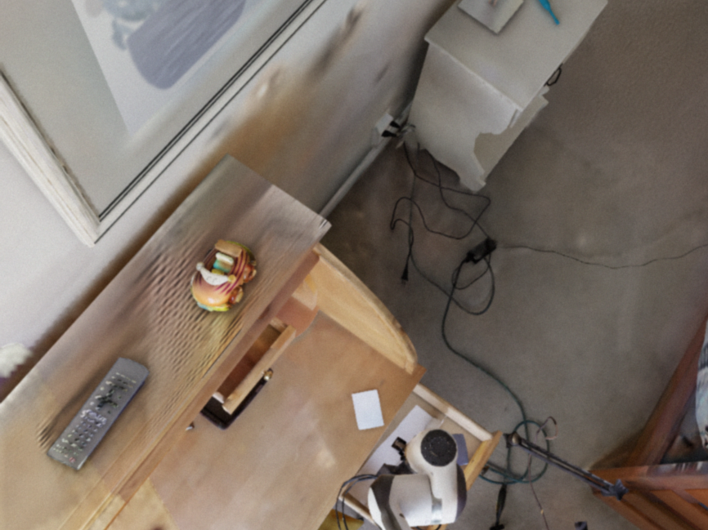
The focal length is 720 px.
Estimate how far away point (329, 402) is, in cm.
166.8
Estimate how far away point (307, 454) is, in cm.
162.7
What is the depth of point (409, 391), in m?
1.707
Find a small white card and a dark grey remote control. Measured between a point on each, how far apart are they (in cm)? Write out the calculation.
Small white card: pixel (366, 399), depth: about 168.1 cm
Dark grey remote control: pixel (105, 416), depth: about 116.8 cm
Gap across the image: about 39.3 cm
Depth gap = 168.1 - 116.8 = 51.3 cm
Distance = sqrt(gap across the image^2 + depth gap^2) = sqrt(39.3^2 + 51.3^2) = 64.6 cm
